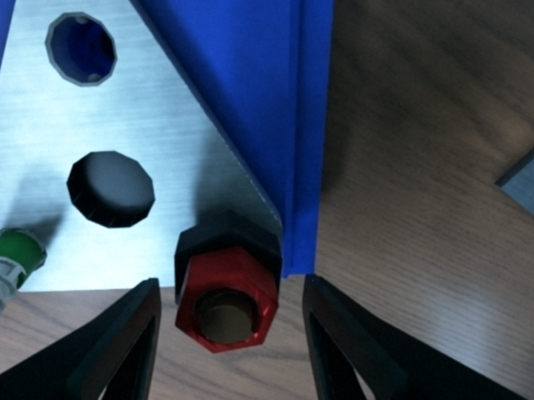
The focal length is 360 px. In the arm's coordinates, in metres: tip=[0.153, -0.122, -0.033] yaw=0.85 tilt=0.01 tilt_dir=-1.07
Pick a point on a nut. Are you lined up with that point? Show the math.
Nut: at (227, 224)
Spot straight below the gripper: (231, 266)
Error right in the picture ≈ -0.001 m
Error up in the picture ≈ 0.023 m
Picture right, in the arm's axes = (cos(yaw), sin(yaw)) = (cos(0.85), sin(0.85)) = (0.660, 0.751)
Picture up, in the arm's axes = (-sin(yaw), cos(yaw)) = (-0.751, 0.660)
Move = error right * picture right + error up * picture up = -0.001 * (0.660, 0.751) + 0.023 * (-0.751, 0.660) = (-0.018, 0.014) m
New position = tip + move = (0.153, -0.122) + (-0.018, 0.014) = (0.135, -0.108) m
Distance to move = sqrt((-0.018)^2 + 0.014^2) = 0.023 m
Lined up (within 0.02 m)? 0.023 >= 0.02, so no
